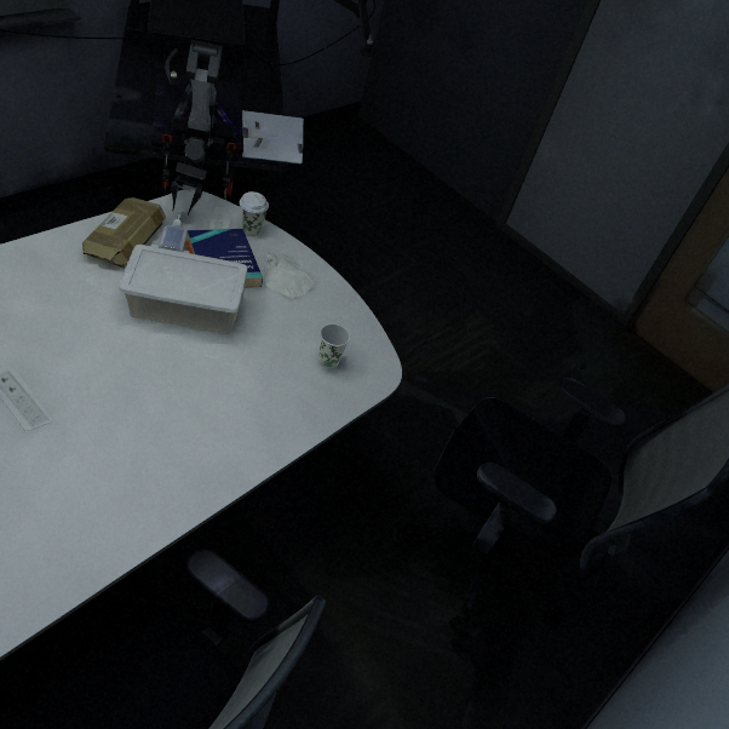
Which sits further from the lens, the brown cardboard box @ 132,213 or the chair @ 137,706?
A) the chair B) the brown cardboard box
B
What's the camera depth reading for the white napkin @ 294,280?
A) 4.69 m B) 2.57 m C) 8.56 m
B
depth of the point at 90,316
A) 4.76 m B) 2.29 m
B
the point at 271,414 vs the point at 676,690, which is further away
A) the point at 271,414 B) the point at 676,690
A
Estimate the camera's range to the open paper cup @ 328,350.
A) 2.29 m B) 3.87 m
A
